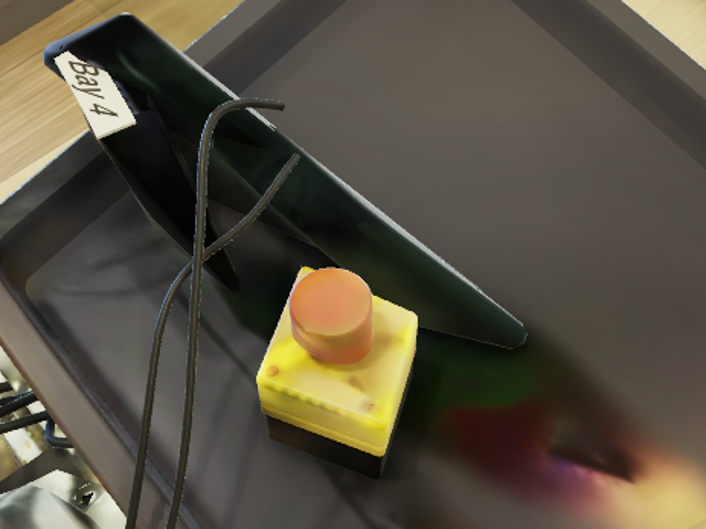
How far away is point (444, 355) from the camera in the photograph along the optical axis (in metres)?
0.66

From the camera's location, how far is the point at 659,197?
70.9cm

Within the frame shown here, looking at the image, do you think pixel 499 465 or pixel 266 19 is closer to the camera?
pixel 499 465

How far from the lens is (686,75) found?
70.9 cm

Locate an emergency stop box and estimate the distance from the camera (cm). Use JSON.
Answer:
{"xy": [314, 348], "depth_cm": 55.5}

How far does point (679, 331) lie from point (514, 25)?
8.82 inches

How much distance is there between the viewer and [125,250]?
0.68 metres

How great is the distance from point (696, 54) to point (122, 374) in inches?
21.70

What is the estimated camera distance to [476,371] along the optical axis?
653 millimetres

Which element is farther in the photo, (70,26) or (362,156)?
(70,26)

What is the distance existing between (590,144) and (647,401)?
163 millimetres

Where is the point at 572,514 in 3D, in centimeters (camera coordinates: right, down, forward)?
(10.8, 12.3, 61.7)

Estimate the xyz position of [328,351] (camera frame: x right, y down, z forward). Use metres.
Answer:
(-0.011, 0.039, 0.551)

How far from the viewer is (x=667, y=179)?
0.71m

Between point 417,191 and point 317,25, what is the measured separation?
0.14m

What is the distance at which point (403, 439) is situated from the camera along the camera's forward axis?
0.63 m

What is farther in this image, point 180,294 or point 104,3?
point 104,3

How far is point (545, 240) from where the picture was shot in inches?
27.30
